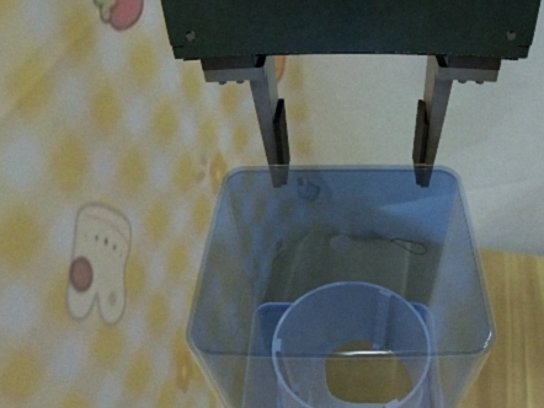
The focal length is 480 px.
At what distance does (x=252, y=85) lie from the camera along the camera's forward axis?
0.706ft

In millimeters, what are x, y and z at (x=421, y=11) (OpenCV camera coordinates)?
(56, -75, 170)

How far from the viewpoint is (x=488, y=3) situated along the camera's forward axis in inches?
6.37

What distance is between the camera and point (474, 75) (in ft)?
0.62

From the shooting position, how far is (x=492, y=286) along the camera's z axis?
507 mm

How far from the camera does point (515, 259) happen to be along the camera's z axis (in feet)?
1.74

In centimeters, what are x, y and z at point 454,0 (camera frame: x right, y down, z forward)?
(6.7, -7.9, 16.4)

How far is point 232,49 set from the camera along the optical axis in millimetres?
193

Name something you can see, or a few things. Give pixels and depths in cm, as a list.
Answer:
- clear blue box (294,252): 18.1 cm

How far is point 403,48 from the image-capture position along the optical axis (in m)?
0.18

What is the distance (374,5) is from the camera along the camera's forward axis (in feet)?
0.56
